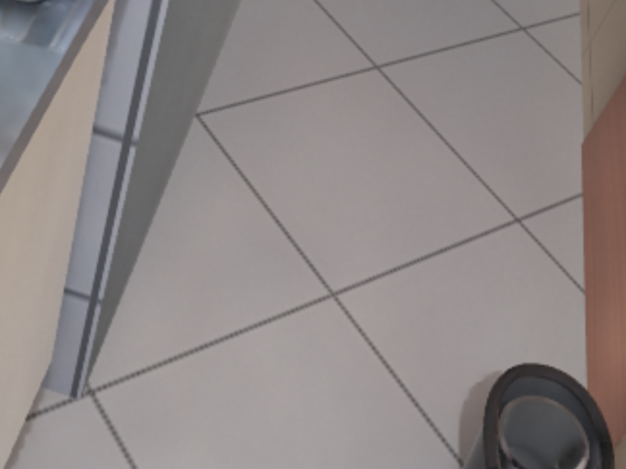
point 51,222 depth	1.07 m
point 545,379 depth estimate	1.62 m
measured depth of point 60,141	0.97 m
